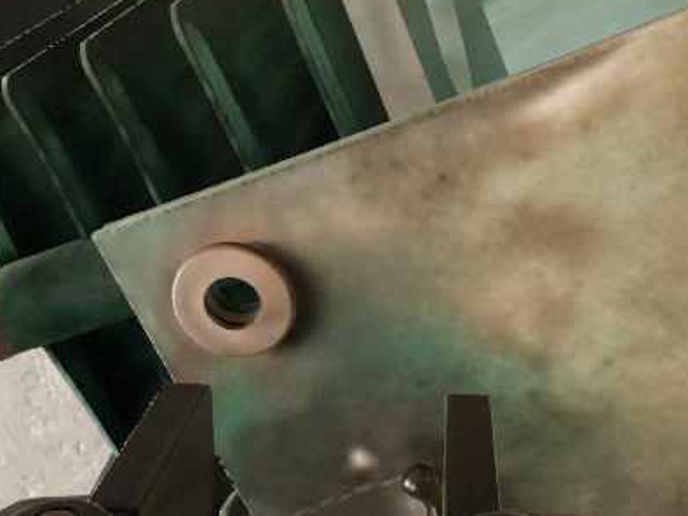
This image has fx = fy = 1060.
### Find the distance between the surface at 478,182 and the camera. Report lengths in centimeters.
18.9 centimeters.

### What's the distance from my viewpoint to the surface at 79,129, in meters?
0.565 meters.

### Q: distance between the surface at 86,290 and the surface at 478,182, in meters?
0.386 meters.

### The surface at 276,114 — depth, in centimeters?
57.8 centimeters.

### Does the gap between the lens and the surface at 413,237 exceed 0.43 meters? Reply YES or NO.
NO.

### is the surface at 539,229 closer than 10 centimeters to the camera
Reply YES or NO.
NO.

